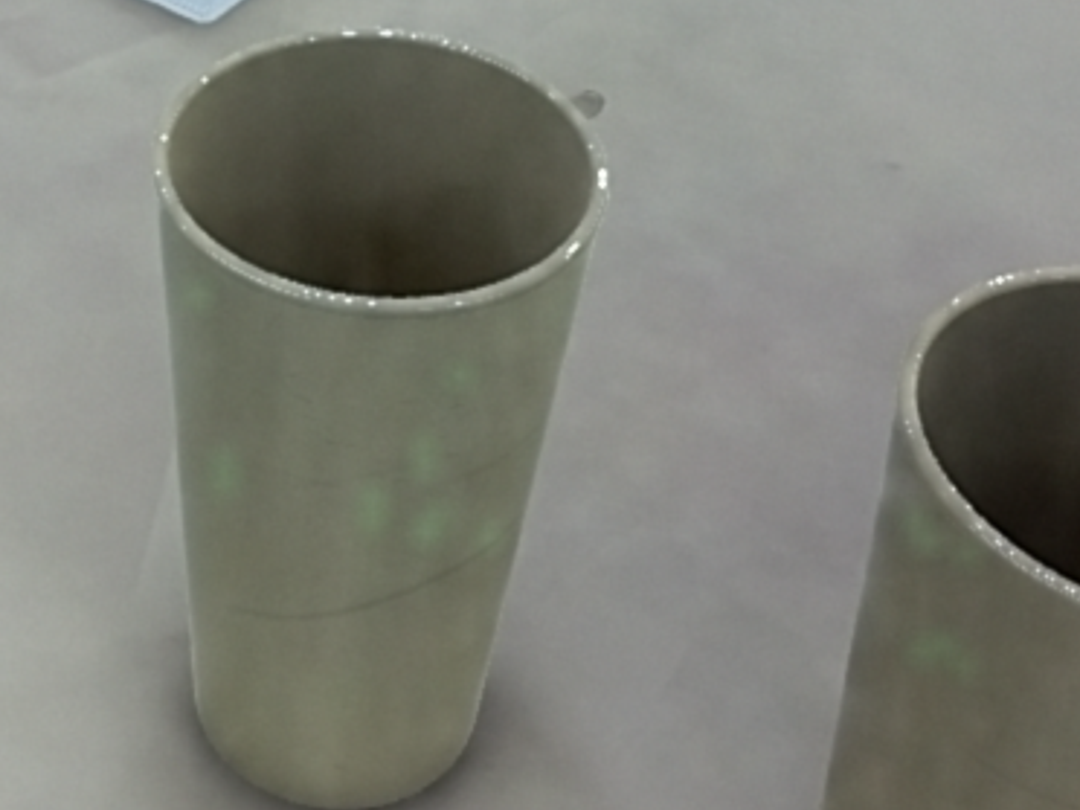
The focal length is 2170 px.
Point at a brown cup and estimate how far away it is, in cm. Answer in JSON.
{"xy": [410, 428], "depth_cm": 40.2}
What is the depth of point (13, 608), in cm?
52.8
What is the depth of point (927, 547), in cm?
35.8
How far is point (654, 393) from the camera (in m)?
0.596
